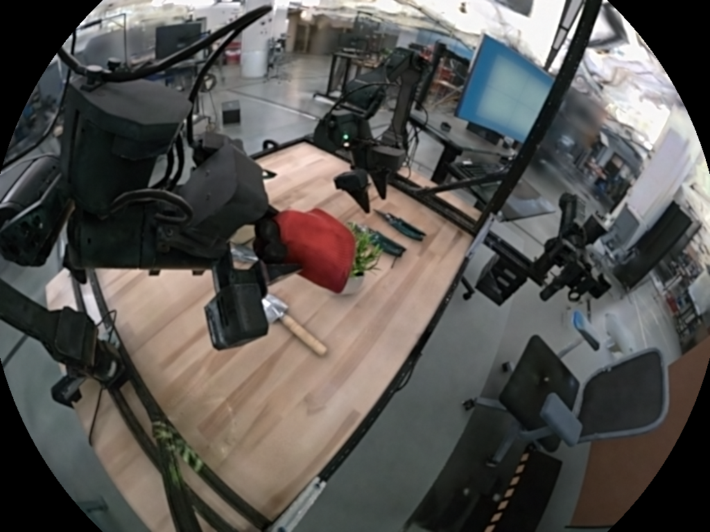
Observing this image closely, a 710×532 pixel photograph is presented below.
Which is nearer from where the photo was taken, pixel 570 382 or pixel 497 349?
pixel 570 382

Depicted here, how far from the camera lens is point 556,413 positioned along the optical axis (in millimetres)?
592

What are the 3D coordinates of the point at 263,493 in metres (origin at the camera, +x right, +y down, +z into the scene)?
(-0.136, 0.338, 0.249)

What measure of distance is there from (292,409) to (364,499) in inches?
39.49

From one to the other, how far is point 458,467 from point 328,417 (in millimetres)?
1200

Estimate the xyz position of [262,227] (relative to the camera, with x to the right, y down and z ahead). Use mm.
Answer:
(-91, -38, 235)

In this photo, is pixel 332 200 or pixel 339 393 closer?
pixel 339 393

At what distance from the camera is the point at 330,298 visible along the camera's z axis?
1.622ft

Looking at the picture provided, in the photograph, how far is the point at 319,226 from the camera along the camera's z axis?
0.26 metres

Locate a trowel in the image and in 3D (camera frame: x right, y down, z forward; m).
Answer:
[276,305], at (-0.144, 0.074, 0.448)

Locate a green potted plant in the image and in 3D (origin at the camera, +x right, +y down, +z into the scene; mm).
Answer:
(351, 288), at (-7, 43, 480)

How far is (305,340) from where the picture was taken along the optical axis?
41.5 centimetres

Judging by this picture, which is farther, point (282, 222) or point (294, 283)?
point (294, 283)

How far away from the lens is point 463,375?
1.33 meters

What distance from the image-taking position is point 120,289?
1.266ft

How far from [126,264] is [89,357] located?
238mm

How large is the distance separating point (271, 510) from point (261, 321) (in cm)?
33.6

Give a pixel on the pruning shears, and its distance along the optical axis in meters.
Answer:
[405, 231], 0.644 meters

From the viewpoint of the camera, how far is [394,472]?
93.4cm

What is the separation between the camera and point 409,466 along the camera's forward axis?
96.2cm
